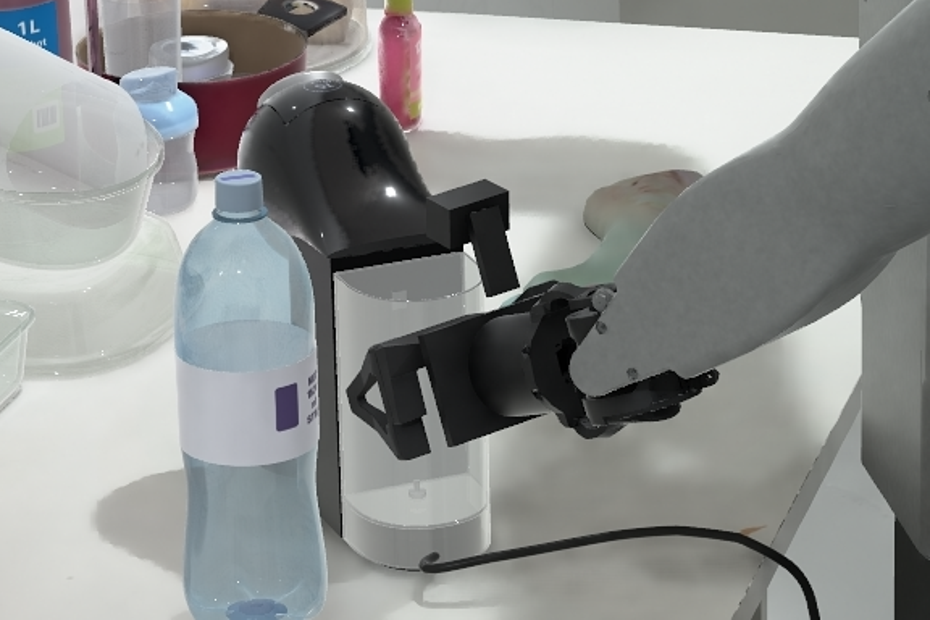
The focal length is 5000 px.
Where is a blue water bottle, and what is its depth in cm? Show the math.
Location: (251, 270)
Edge pixels: (177, 417), (317, 412)
Span in the image = √((317 - 177)² + (417 - 412)²) = 140 px
Physical span ≈ 8.4 cm
Distance = focal length · physical span / span in the image = 5000 · 8.4 / 140 = 300.0 cm
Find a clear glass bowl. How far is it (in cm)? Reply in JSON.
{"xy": [73, 225], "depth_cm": 342.2}
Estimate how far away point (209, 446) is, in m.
2.969
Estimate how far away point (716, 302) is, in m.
2.620
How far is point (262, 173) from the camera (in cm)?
316.6
